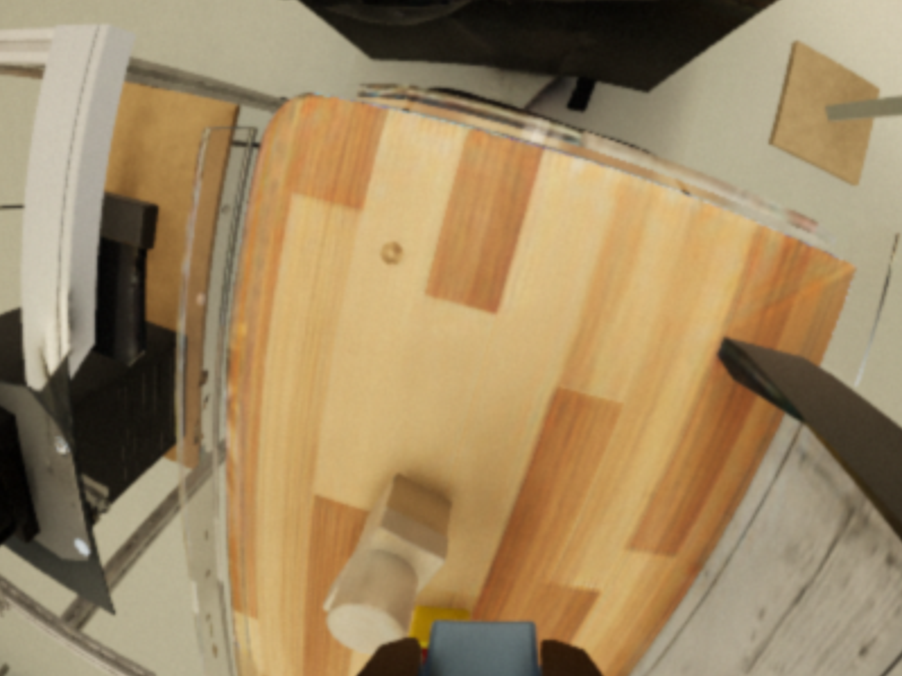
(1) Is the white wooden cylinder located at (385, 598) less than 90 millimetres from where the fingers end? (Y/N)
Solution: Y
